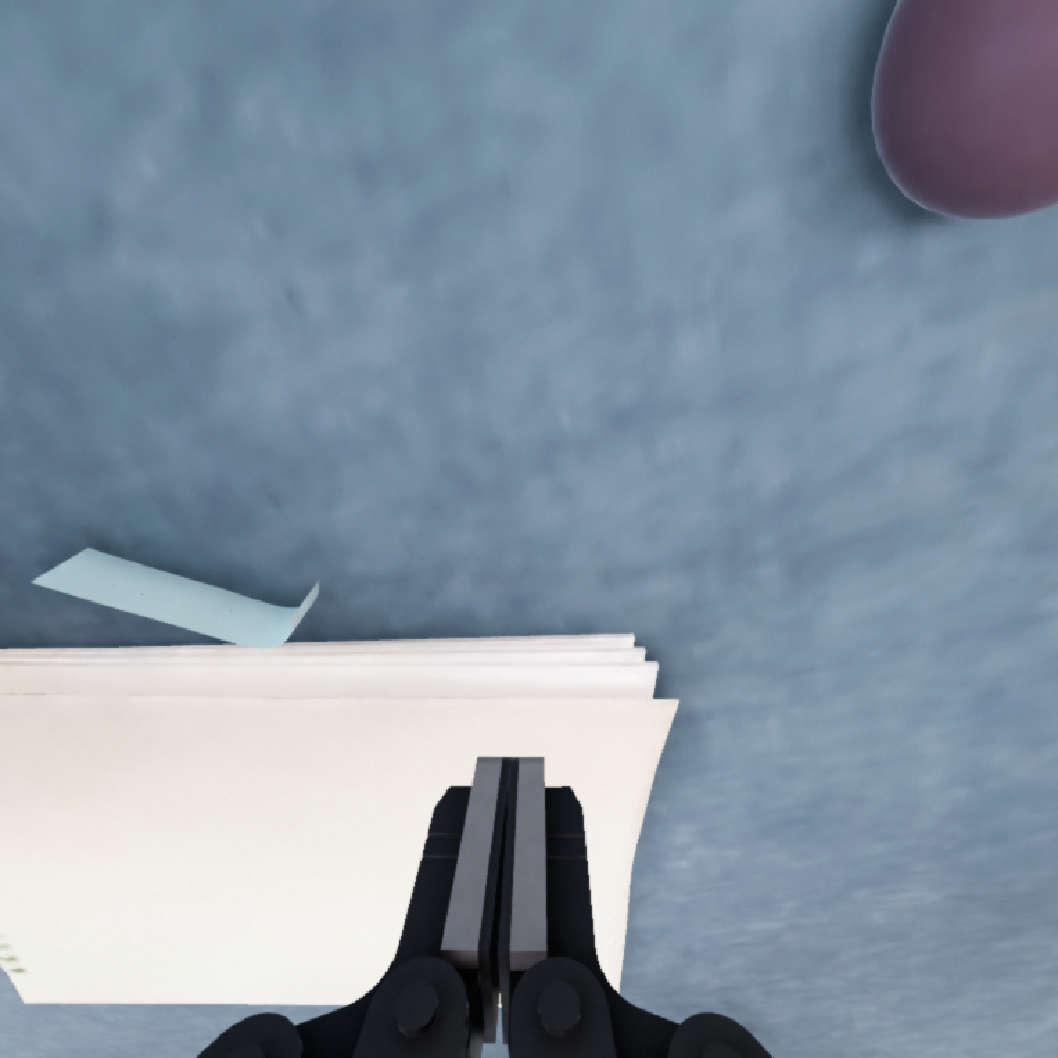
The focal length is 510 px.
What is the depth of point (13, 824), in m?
0.19
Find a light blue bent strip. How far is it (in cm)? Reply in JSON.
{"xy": [198, 606], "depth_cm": 14.5}
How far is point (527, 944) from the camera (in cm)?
6.9
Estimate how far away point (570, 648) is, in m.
0.16
